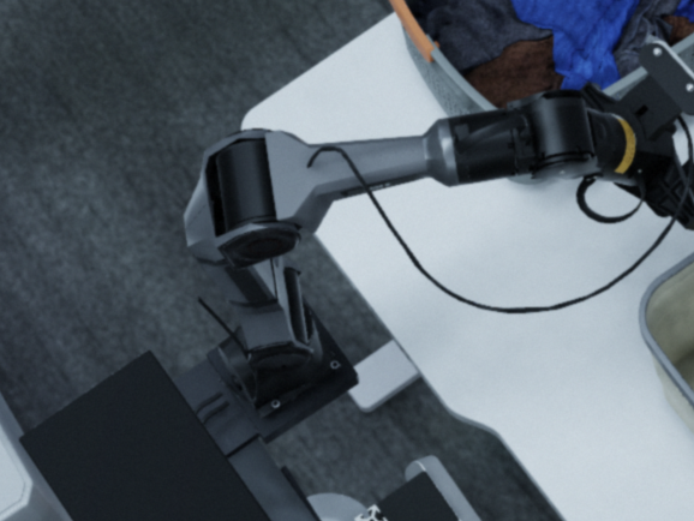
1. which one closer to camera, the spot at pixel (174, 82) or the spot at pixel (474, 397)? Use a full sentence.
Comparing the spot at pixel (174, 82) and the spot at pixel (474, 397), the smaller distance from the camera belongs to the spot at pixel (474, 397).
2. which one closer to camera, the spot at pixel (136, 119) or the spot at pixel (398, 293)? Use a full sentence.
Comparing the spot at pixel (136, 119) and the spot at pixel (398, 293), the smaller distance from the camera belongs to the spot at pixel (398, 293).
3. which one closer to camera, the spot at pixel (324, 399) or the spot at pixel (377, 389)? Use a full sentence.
Comparing the spot at pixel (324, 399) and the spot at pixel (377, 389), the smaller distance from the camera belongs to the spot at pixel (324, 399).
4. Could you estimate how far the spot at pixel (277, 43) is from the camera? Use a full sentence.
From where the picture was taken, the spot at pixel (277, 43) is about 3.36 meters away.
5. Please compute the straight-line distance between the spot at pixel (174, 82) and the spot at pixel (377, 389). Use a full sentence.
Between the spot at pixel (174, 82) and the spot at pixel (377, 389), the distance is 0.56 meters.
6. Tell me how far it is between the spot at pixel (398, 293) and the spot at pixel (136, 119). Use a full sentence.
Going straight from the spot at pixel (398, 293) to the spot at pixel (136, 119) covers 1.02 meters.
